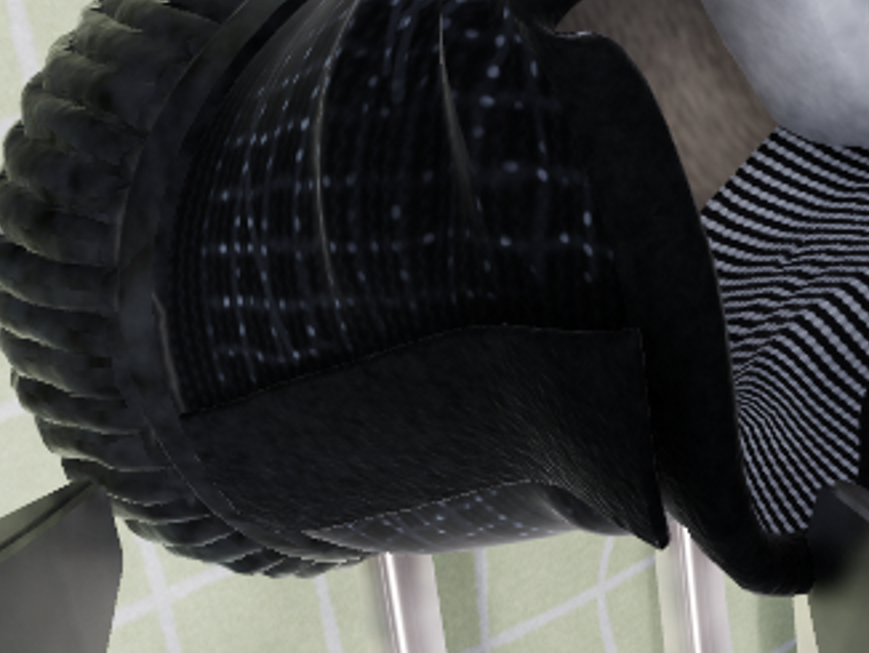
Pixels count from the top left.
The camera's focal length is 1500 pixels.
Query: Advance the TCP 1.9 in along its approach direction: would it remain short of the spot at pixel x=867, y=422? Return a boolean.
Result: false
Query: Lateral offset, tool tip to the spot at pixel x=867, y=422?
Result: right: 4 cm
